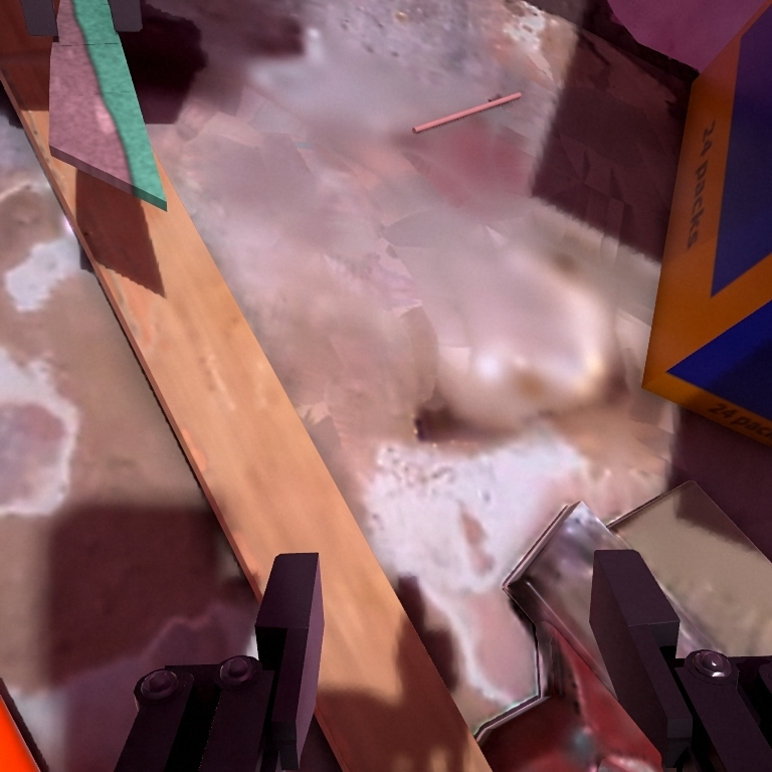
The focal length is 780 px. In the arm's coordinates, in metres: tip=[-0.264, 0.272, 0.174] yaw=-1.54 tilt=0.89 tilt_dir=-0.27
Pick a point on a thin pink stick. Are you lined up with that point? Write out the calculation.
Thin pink stick: pixel (474, 111)
Going straight down, the gripper lands at: (303, 667)
Gap right in the picture ≈ 0.075 m
Gap up in the picture ≈ 0.254 m
Picture right, in the arm's axes = (cos(yaw), sin(yaw)) = (cos(-1.54), sin(-1.54)) = (0.031, -1.000)
Picture up, in the arm's axes = (-sin(yaw), cos(yaw)) = (1.000, 0.031)
Move = gap right × picture right + gap up × picture up = 0.075 × (0.031, -1.000) + 0.254 × (1.000, 0.031) = (0.256, -0.067) m
Target = tip + move = (-0.264, 0.272) + (0.256, -0.067) = (-0.008, 0.205) m
Distance to move = √(0.256² + (-0.067)²) = 0.265 m
Lined up (within 0.02 m)? 0.265 ≥ 0.02, so no
